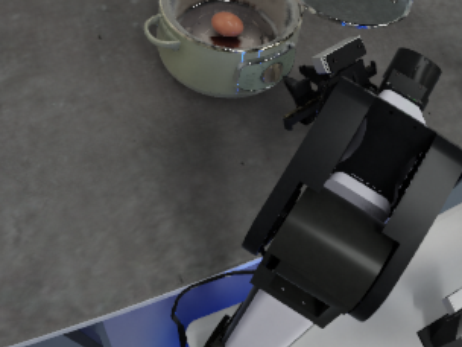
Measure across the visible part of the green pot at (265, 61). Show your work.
Real span: about 23.4 cm
Edge pixels: (153, 15), (297, 39)
Span in pixels = sqrt((297 - 153)^2 + (39 - 15)^2) = 146 px
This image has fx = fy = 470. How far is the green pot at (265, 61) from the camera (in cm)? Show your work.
Depth = focal length * real span / span in pixels = 470 * 23.4 / 146 = 75.3 cm
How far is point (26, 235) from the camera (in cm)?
64.4
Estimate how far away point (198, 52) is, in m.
0.688
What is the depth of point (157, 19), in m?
0.718
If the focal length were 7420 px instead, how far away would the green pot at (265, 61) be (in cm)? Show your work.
Depth = focal length * real span / span in pixels = 7420 * 23.4 / 146 = 1189.2 cm
